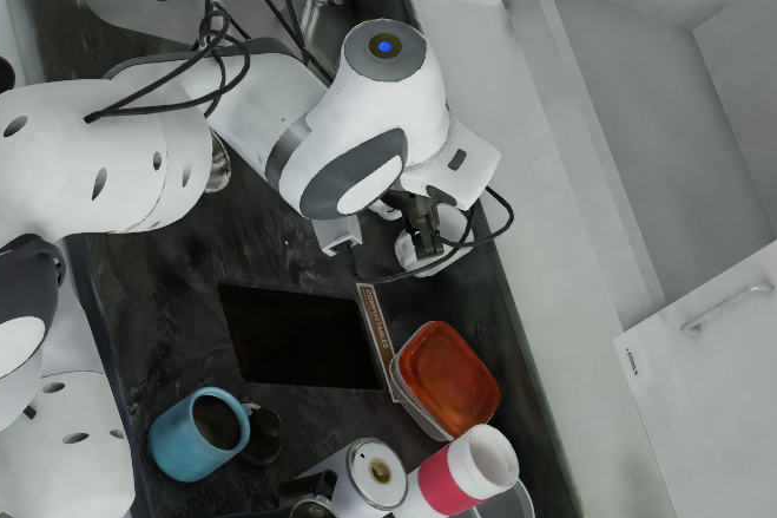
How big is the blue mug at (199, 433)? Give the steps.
Physical size ≈ 11.5 cm
Edges: (156, 464), (242, 403)
Apparent size = √((242 − 156)² + (464 − 403)²) = 105 px
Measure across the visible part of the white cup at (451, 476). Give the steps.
Physical size ≈ 8.2 cm
Edges: (438, 450), (467, 509)
Apparent size = √((467 − 438)² + (509 − 450)²) = 66 px
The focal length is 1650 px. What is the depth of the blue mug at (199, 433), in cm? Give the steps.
Distance = focal length × physical size / apparent size = 1650 × 11.5 / 105 = 180.7 cm
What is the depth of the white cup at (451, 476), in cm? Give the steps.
Distance = focal length × physical size / apparent size = 1650 × 8.2 / 66 = 205.0 cm
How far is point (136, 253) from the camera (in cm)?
196.6
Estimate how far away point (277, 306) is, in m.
2.17
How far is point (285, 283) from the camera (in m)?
2.14
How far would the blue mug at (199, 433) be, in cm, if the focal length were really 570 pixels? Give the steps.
Distance = focal length × physical size / apparent size = 570 × 11.5 / 105 = 62.4 cm
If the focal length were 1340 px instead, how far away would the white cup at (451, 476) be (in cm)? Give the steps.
Distance = focal length × physical size / apparent size = 1340 × 8.2 / 66 = 166.5 cm
